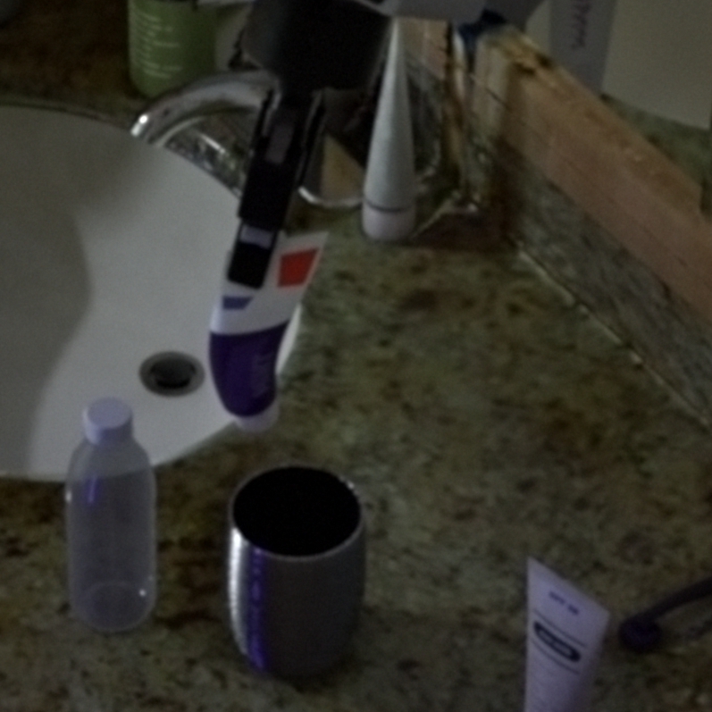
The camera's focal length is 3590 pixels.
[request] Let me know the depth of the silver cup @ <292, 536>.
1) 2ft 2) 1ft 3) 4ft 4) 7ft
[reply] 4
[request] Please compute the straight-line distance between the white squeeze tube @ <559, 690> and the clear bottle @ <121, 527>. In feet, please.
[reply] 1ft
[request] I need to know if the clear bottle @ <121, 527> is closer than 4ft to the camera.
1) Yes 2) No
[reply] 2
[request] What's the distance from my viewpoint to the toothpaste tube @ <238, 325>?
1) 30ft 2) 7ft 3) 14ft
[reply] 2
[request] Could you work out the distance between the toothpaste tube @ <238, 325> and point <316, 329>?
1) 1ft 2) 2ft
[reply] 1
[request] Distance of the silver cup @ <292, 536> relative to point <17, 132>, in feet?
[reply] 2ft
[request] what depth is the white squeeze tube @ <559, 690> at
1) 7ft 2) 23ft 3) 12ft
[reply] 1
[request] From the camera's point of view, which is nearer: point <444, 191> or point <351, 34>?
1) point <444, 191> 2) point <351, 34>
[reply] 2
